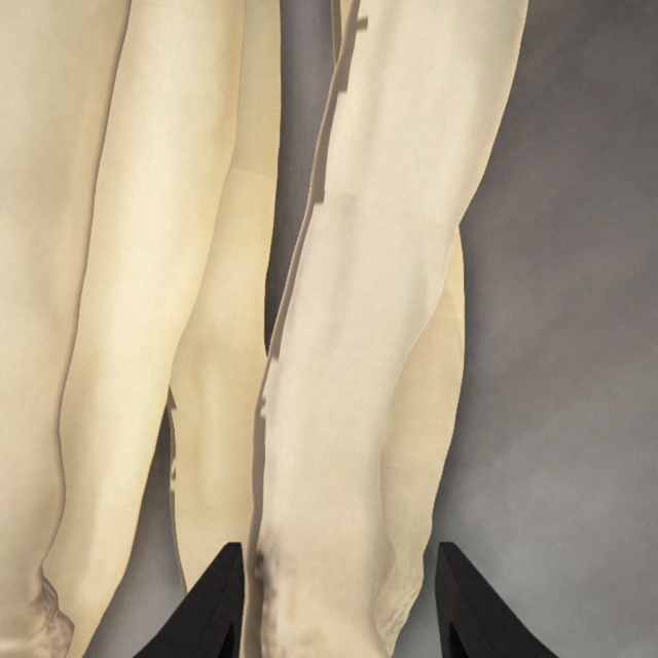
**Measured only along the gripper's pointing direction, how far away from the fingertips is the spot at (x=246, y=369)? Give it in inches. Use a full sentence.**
The axial distance from the jaws to the spot at (x=246, y=369) is 1.8 in.

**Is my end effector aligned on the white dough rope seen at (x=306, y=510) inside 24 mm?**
Yes.

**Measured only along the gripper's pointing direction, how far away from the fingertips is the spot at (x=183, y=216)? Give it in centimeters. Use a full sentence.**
The fingertips would come level with the spot at (x=183, y=216) after a forward move of 4.9 cm.

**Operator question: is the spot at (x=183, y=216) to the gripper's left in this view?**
Yes.

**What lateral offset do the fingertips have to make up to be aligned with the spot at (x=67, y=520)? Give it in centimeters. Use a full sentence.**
The left/right displacement of the spot at (x=67, y=520) relative to the tool tip is 6.7 cm left.

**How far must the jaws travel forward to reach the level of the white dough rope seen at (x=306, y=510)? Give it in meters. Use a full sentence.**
In the gripper's forward direction, the gap from the tips to the white dough rope seen at (x=306, y=510) measures 0.006 m.

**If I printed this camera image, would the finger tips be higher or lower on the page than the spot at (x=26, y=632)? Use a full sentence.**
The finger tips are higher in the camera image.

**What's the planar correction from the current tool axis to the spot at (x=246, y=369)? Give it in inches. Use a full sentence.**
In the gripper's own frame, pointing the fingers straight at the spot at (x=246, y=369) calls for a shift of 1.0 in left and 0.8 in up.

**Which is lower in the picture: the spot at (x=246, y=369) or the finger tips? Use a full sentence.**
The finger tips are lower in the picture.

